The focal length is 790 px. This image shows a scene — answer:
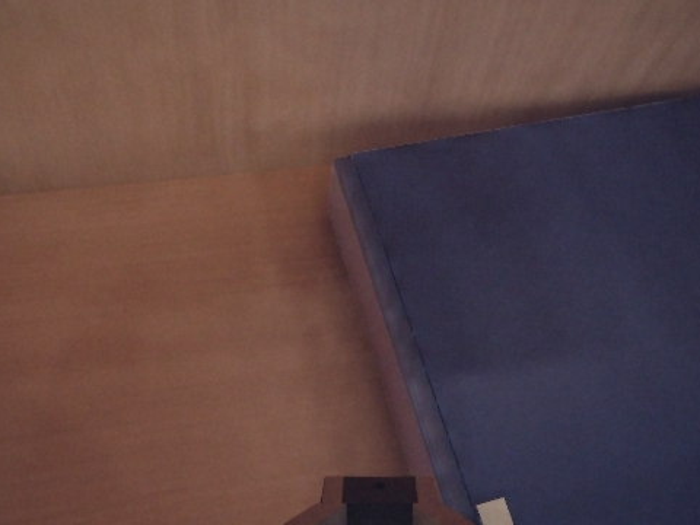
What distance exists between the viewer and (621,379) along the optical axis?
273 mm

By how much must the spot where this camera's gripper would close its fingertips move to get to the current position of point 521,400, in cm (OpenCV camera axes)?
(5.0, -1.7, 5.3)

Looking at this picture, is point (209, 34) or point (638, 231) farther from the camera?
point (638, 231)

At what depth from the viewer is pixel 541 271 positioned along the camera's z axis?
0.291m

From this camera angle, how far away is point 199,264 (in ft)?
1.072

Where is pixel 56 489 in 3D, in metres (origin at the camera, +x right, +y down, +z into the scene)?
(-0.102, 0.079, 0.281)

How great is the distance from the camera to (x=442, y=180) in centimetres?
30.7

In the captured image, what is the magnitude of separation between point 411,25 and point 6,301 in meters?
0.187

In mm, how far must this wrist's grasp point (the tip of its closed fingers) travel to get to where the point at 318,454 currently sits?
83

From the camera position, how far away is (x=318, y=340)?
31.5 cm

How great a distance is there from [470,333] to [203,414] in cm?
10.4

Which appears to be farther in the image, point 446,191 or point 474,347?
point 446,191

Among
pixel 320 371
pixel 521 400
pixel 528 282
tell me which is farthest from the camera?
pixel 320 371

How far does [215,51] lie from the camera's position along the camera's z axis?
0.282 m

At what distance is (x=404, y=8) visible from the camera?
27.9cm

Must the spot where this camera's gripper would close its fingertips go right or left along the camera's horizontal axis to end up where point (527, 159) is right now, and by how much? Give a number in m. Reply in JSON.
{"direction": "right", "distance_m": 0.063}

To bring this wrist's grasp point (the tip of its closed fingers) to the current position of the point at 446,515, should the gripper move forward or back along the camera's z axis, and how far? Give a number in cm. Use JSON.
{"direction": "back", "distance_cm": 2.8}

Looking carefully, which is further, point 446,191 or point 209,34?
point 446,191

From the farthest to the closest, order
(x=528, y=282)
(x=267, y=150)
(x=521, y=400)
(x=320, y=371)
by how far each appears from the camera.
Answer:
(x=267, y=150)
(x=320, y=371)
(x=528, y=282)
(x=521, y=400)

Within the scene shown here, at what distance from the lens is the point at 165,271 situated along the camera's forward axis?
1.063 ft

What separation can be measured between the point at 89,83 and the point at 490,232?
0.155 m

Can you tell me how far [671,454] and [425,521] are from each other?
0.117 meters

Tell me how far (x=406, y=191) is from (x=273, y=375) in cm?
8.7

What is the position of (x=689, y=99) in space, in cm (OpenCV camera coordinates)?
(14.8, -7.1, 34.1)

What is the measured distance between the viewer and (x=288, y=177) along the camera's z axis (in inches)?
13.81

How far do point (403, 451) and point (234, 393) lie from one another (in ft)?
0.221

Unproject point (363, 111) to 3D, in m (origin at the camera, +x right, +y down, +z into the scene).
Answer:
(0.006, -0.062, 0.326)
